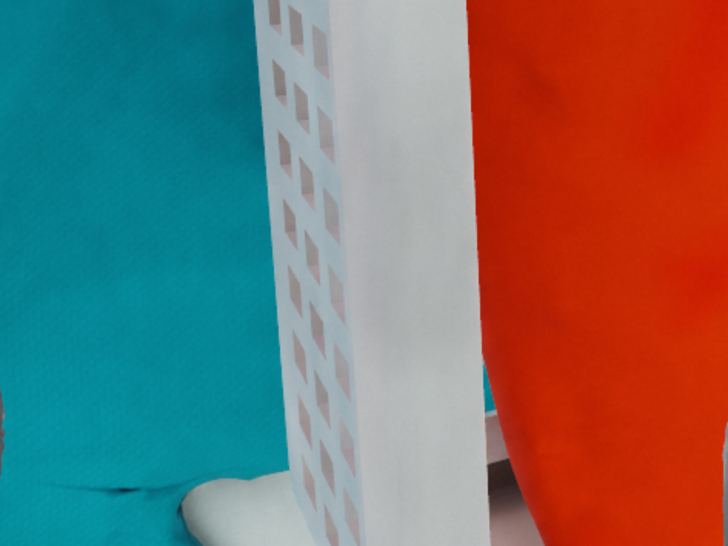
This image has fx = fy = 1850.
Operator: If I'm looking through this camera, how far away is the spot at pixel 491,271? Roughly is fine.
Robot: 27 centimeters, roughly.
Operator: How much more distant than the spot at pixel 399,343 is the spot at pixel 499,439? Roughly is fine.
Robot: The spot at pixel 499,439 is 14 centimeters farther back.
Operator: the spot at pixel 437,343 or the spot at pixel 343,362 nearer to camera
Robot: That would be the spot at pixel 437,343.
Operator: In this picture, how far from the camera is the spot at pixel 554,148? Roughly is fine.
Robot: The spot at pixel 554,148 sits about 25 centimeters away.
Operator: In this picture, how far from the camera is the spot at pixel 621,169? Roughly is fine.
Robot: Roughly 25 centimeters from the viewpoint.
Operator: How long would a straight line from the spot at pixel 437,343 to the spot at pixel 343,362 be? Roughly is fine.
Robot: Straight line: 7 centimeters.
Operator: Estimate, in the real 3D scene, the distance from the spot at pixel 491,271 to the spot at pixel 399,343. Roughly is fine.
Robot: About 9 centimeters, straight-line.
